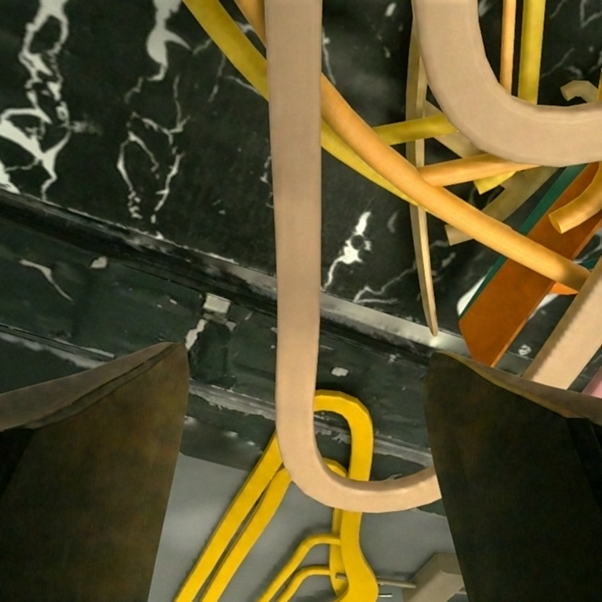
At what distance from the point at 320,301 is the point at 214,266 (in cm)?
5.4

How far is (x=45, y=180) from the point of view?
21.2 centimetres

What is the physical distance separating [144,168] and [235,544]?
282mm

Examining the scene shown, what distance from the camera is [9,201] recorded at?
0.228 meters

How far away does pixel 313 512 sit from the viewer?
0.371 metres

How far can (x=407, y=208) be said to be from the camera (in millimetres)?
225

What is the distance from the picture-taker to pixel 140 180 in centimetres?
21.4

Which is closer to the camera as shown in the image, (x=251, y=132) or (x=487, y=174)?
(x=487, y=174)

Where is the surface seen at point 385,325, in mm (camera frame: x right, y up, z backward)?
(43, -13, -281)

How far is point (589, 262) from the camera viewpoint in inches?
8.32

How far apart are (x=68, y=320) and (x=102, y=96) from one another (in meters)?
0.114

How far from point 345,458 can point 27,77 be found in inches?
9.99

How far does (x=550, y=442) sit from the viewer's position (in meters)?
0.063

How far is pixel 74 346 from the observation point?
276 mm

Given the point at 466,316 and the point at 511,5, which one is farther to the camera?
the point at 466,316

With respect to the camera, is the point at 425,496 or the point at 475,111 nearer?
the point at 475,111

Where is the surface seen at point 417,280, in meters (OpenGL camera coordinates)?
(0.052, 0.009, -0.248)
